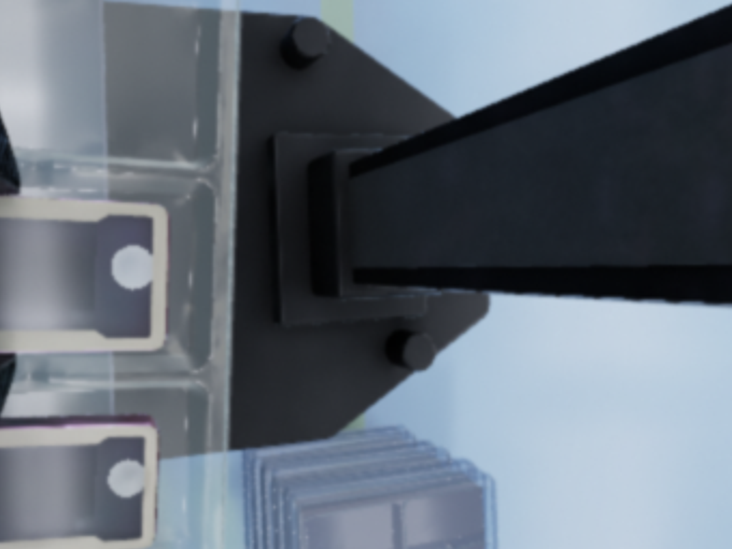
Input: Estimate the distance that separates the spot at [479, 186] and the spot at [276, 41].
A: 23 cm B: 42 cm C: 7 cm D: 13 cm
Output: B
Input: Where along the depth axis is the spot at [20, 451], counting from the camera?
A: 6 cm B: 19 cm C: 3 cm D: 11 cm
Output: B
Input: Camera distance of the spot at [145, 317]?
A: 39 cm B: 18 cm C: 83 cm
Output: B
